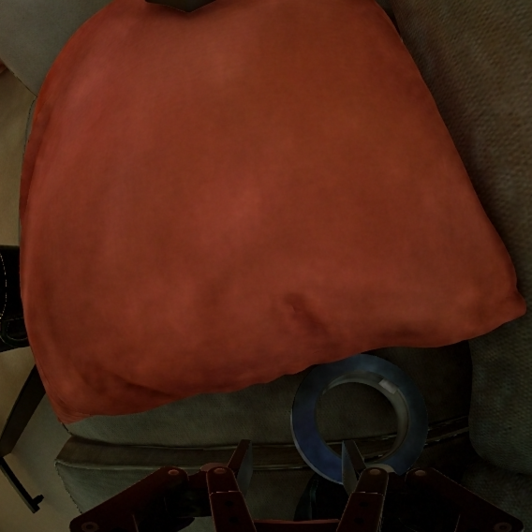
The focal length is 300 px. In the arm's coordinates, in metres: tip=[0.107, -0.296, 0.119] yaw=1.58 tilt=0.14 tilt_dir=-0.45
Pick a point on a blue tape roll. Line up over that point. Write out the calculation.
Blue tape roll: pixel (388, 377)
Spot straight below the gripper: (302, 415)
Offset right in the image: about 0.068 m
Offset up in the image: about 0.017 m
Image right, in the arm's axes = (cos(yaw), sin(yaw)) = (cos(1.58), sin(1.58)) = (-0.009, 1.000)
Image up, in the arm's axes = (-sin(yaw), cos(yaw)) = (-1.000, -0.009)
Move = offset right * image right + offset up * image up = 0.068 * (-0.009, 1.000) + 0.017 * (-1.000, -0.009) = (-0.018, 0.068) m
Target = tip + move = (0.107, -0.296) + (-0.018, 0.068) = (0.089, -0.228) m
Distance to move = sqrt((-0.018)^2 + 0.068^2) = 0.070 m
Lined up before the move (within 0.02 m)? 0.070 >= 0.02, so no
